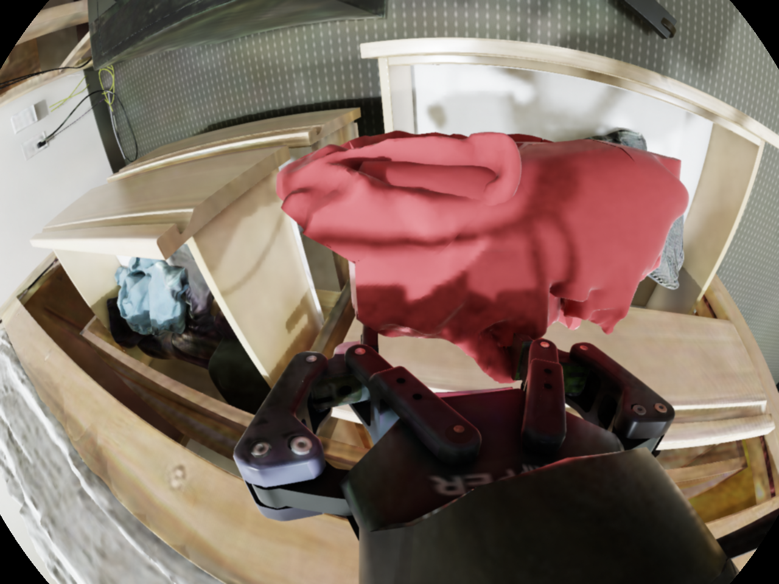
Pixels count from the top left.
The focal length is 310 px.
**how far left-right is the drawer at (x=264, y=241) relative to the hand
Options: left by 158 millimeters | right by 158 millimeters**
left by 158 millimeters

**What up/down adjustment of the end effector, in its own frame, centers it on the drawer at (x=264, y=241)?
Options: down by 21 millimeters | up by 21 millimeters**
up by 21 millimeters

